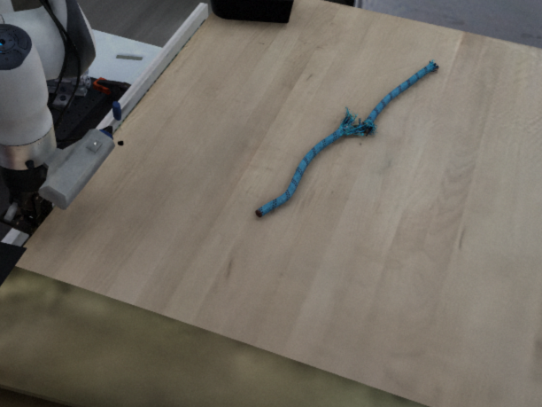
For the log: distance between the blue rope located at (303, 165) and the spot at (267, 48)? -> Approximately 33.7 cm.
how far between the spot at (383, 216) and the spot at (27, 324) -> About 64.7 cm.
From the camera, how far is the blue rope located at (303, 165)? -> About 113.6 cm.
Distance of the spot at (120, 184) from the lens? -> Estimated at 111.6 cm.
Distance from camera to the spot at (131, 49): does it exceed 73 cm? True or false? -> True.
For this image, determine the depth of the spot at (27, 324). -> 54.4 cm or so.
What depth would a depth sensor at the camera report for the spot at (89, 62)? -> I'd say 99.2 cm.
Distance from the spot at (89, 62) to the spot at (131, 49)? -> It comes to 60.4 cm.
